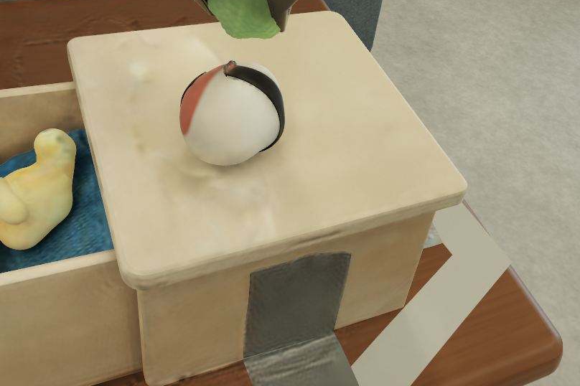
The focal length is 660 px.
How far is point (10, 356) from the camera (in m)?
0.26
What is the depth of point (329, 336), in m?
0.34
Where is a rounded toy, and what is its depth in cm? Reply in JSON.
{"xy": [231, 100], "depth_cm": 25.5}
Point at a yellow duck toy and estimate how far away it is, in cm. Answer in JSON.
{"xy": [43, 200], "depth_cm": 28.7}
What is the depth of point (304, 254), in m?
0.28
